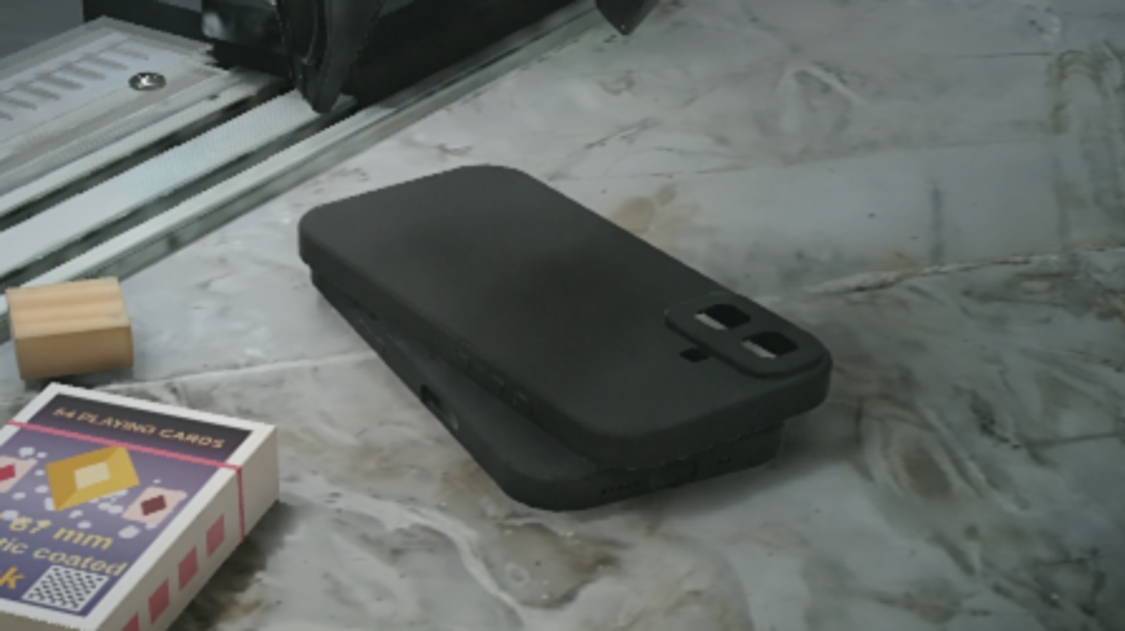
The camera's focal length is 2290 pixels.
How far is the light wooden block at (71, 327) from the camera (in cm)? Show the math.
True span ≈ 3.1 cm
Opposite edges: (10, 335), (130, 320)
Apparent span = √((130 − 10)² + (335 − 320)²) = 121 px
Distance from the camera = focal length × true span / apparent span = 2290 × 3.1 / 121 = 58.7 cm
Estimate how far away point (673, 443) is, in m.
0.536
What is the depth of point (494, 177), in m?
0.654
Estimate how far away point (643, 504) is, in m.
0.544
